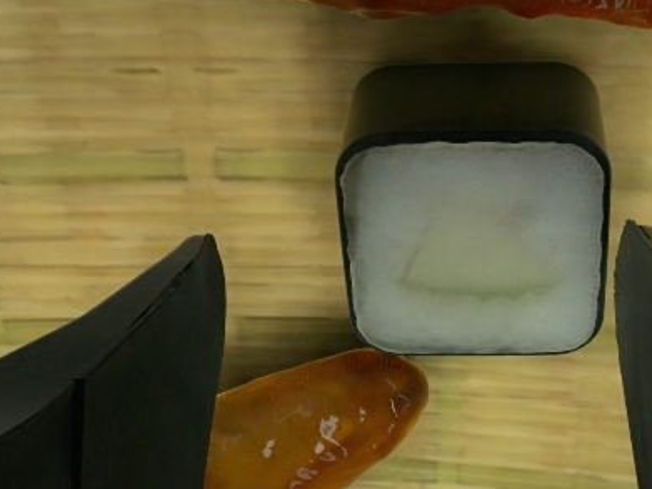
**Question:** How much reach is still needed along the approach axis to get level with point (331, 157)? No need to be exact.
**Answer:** 3 cm

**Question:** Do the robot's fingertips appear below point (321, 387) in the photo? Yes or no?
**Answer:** No

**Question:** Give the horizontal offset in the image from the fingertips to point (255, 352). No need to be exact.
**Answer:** 3 cm left

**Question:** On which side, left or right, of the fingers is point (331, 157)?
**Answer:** Left

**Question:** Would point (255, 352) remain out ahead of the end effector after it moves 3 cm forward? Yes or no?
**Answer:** No

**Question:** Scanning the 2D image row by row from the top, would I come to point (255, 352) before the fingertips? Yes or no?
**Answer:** No

